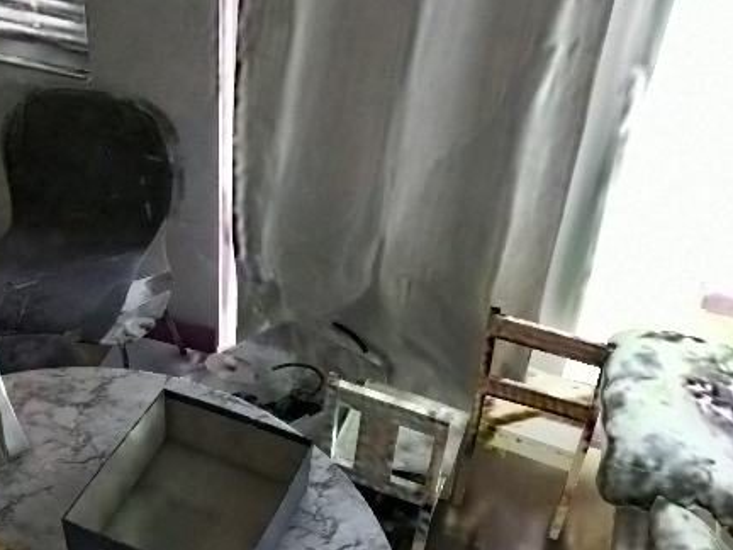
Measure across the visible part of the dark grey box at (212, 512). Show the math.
True size ~ 29.3 cm
Endpoints: (101, 466), (279, 540)
Apparent size = sqrt((279 - 101)**2 + (540 - 466)**2) = 193 px
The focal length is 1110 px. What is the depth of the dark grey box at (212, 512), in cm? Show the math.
Distance from the camera = focal length * true size / apparent size = 1110 * 29.3 / 193 = 168.5 cm
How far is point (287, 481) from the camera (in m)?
1.81
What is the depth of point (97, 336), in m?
2.50
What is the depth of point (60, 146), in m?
2.72
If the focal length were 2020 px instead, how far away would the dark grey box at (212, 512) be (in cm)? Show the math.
Distance from the camera = focal length * true size / apparent size = 2020 * 29.3 / 193 = 306.7 cm
